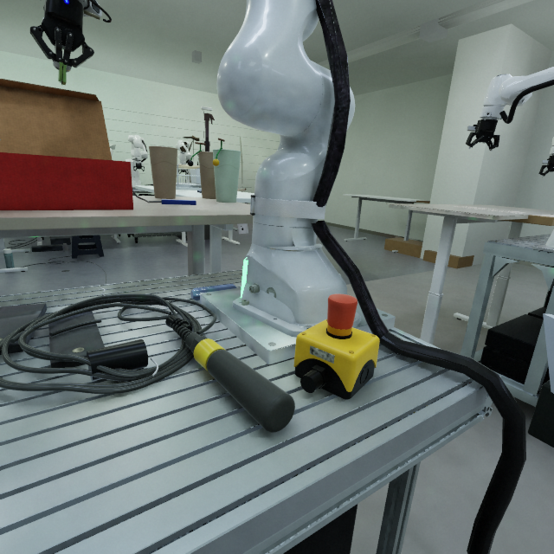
Input: please estimate depth for point [21, 194]
Output: I'd estimate 0.597 metres.
Input: Please determine how far apart the tan cup at [167, 164] and point [270, 526] are.
Output: About 1.022 metres.
Input: Is it the case that the emergency stop button at [331, 346] is closer to the camera than the green cup at [222, 183]? Yes or no?
Output: Yes
Input: Which of these two is further from the camera: the coil at [113, 368], the tan cup at [167, 164]?
Output: Farther: the tan cup
